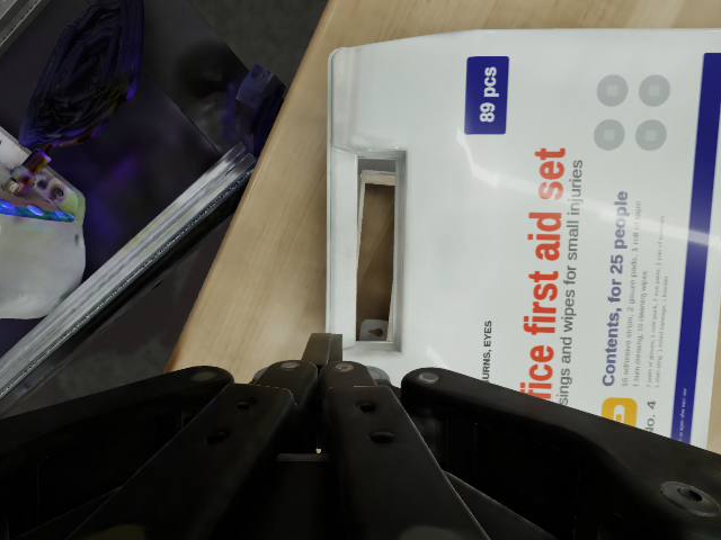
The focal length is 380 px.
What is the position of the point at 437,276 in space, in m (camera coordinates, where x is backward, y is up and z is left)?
(-0.201, -0.003, -0.040)

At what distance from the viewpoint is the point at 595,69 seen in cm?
18.9

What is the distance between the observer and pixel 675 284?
19.8 cm

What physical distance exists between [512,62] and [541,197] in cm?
6.8

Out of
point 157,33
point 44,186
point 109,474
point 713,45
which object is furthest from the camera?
point 157,33

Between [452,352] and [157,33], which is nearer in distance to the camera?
[452,352]

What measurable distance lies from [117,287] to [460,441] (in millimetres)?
393

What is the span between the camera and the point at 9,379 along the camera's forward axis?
14.75 inches

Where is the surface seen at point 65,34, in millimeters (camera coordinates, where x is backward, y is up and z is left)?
(-359, 233, 291)

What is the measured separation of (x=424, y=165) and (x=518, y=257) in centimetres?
6.8

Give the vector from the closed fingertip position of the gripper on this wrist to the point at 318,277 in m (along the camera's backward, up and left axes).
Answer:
(-0.136, 0.027, 0.018)

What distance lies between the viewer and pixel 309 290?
0.882 feet

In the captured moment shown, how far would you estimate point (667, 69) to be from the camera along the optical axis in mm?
189

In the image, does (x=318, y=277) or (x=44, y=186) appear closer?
(x=318, y=277)

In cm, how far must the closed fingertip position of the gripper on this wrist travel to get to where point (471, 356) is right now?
10.0

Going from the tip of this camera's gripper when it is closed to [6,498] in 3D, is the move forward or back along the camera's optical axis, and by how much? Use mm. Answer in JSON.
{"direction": "back", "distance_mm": 84}

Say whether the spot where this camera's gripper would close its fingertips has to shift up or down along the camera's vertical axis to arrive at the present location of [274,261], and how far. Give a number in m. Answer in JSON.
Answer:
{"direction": "up", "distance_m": 0.038}

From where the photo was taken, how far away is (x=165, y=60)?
0.392 meters

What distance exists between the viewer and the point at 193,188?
0.349 meters

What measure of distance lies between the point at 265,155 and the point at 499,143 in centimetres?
15.3

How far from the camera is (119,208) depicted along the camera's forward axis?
39.7 cm

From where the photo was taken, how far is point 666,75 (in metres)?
0.189

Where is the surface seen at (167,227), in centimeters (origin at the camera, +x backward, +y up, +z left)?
(-36.1, 4.1, 19.0)

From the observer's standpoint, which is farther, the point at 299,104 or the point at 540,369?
the point at 299,104

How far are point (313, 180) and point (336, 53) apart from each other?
0.081m

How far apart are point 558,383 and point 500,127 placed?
135 millimetres

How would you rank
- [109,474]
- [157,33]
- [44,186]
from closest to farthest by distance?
[109,474] → [44,186] → [157,33]
